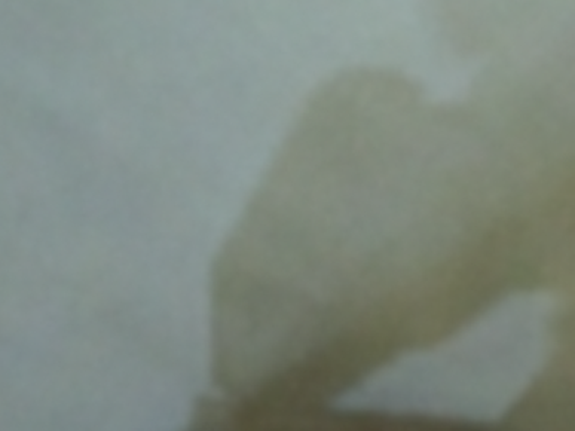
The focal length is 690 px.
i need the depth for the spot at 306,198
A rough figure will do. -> 16cm
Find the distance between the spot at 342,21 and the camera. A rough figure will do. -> 15cm
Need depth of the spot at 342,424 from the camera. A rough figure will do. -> 16cm
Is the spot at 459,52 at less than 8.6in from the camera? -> Yes
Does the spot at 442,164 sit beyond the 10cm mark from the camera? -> Yes
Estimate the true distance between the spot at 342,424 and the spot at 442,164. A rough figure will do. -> 6cm
